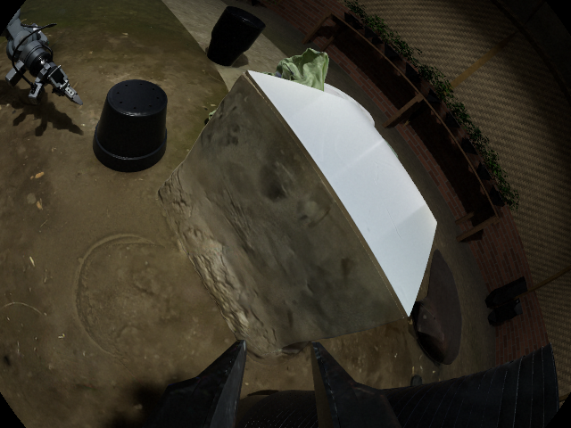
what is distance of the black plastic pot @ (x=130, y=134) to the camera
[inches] approximately 16.3 inches
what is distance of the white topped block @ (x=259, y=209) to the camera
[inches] approximately 13.2 inches
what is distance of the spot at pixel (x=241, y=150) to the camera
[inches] approximately 12.9 inches
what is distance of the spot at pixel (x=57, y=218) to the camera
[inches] approximately 12.9 inches
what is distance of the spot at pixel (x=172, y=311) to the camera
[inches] approximately 16.1 inches
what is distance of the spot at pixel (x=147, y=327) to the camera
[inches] approximately 14.2 inches
